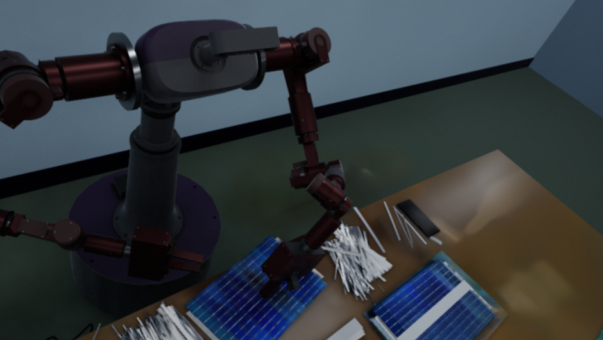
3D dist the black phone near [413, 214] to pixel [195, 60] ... 0.9 meters
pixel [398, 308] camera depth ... 1.2 meters
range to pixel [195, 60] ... 1.0 meters
